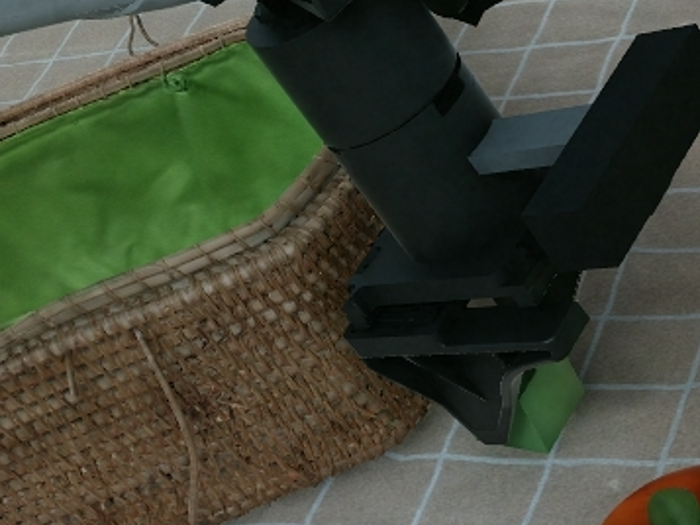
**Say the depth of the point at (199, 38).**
around 1080 millimeters

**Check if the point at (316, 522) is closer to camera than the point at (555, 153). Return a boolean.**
false

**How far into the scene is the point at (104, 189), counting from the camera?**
around 915 millimeters

